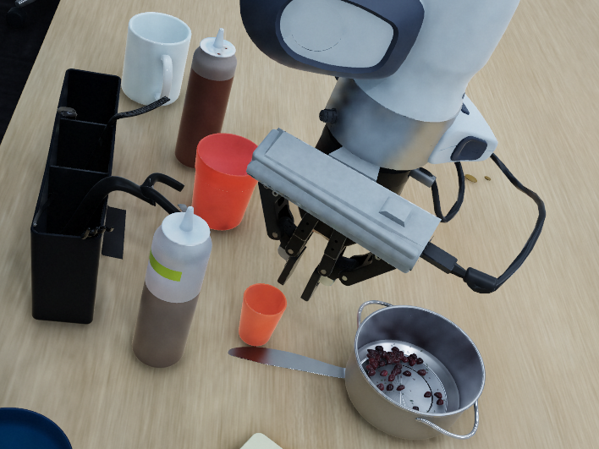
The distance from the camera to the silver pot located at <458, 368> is 80 centimetres.
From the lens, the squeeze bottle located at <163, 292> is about 68 centimetres away.
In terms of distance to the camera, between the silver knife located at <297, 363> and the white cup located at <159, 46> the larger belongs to the white cup.
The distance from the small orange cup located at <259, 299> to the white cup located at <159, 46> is 36 centimetres.
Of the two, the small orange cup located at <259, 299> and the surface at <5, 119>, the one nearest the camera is the small orange cup located at <259, 299>.
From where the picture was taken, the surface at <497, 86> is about 131 centimetres away.
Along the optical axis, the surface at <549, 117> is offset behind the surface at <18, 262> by 48 centimetres.
